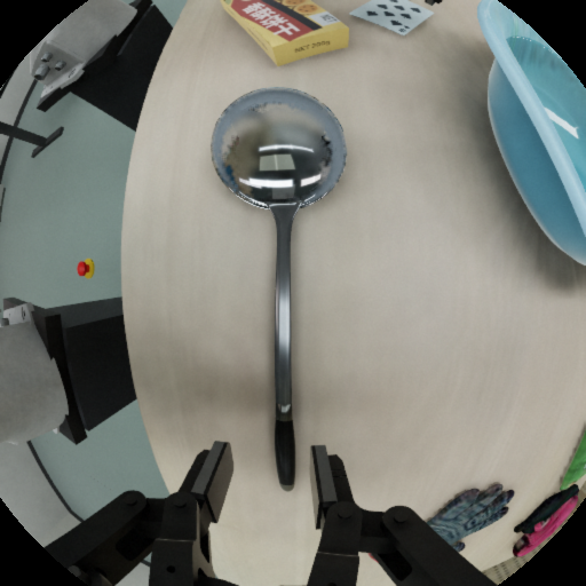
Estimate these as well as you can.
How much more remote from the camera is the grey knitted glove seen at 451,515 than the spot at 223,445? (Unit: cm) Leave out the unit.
3.9
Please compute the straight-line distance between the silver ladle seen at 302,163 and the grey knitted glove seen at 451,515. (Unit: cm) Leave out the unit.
33.4
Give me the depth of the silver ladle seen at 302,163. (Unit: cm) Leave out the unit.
13.2
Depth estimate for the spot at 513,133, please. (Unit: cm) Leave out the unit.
8.4
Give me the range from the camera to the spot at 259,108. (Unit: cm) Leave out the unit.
10.3
